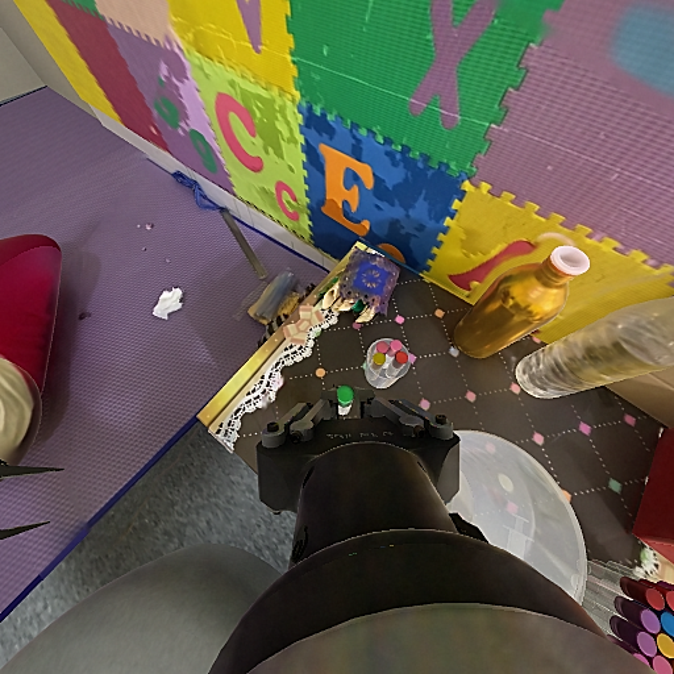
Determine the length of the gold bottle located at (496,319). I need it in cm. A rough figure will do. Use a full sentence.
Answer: Taking its longest dimension, the gold bottle located at (496,319) measures about 17 centimetres.
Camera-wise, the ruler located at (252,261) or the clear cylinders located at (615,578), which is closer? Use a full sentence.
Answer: Between the ruler located at (252,261) and the clear cylinders located at (615,578), the one more in the foreground is the clear cylinders.
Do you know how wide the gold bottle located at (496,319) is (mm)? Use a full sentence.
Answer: From the image, the width of the gold bottle located at (496,319) is estimated at 78 millimetres.
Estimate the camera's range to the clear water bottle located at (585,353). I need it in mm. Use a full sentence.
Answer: The clear water bottle located at (585,353) appears at a camera distance of 281 millimetres.
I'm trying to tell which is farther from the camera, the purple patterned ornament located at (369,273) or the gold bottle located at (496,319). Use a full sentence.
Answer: As for the purple patterned ornament located at (369,273) and the gold bottle located at (496,319), the farther away is the purple patterned ornament.
